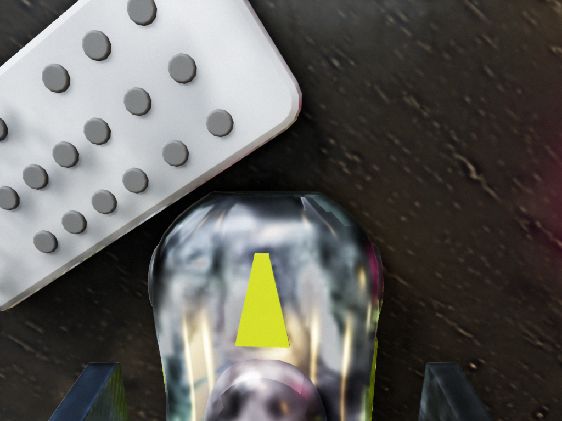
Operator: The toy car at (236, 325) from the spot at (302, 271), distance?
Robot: 1.9 cm
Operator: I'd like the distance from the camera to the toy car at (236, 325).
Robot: 9.0 cm
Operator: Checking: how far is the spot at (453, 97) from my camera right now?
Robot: 9.1 cm
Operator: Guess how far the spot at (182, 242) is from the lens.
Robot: 8.9 cm
